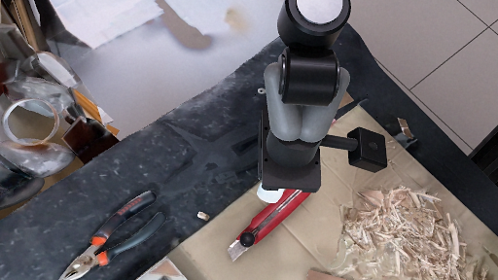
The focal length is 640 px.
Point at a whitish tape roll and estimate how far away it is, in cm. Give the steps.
Pixel: (56, 124)
Edges: (1, 122), (59, 122)
Span in the image = 59 − 1 = 58 px
Real span ≈ 8.9 cm
Depth = focal length × real span ÷ span in the image = 640 × 8.9 ÷ 58 = 98.2 cm
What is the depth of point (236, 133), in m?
0.979
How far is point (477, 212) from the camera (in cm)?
95.9
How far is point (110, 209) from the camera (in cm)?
90.8
